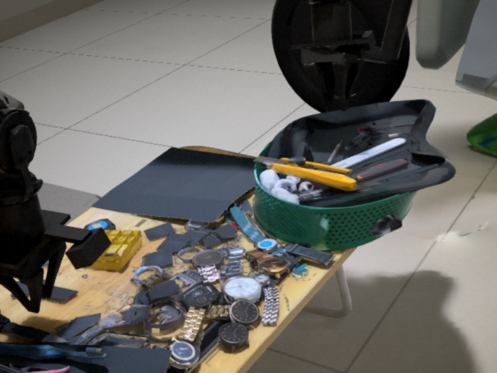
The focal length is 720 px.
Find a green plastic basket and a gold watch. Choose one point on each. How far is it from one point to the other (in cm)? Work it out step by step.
Green plastic basket: pixel (296, 217), depth ≈ 96.2 cm
Gold watch: pixel (189, 353), depth ≈ 78.2 cm
Difference in the image plane ≈ 18.9 cm
Depth difference = 96.2 − 78.2 = 18.0 cm
Straight-line distance = √(difference in the image plane² + depth difference²) = √(18.9² + 18.0²) = 26.1 cm
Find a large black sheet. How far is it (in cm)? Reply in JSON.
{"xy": [172, 192], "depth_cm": 114.8}
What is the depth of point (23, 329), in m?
0.870
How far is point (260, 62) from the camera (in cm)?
260.5
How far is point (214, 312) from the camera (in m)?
0.853
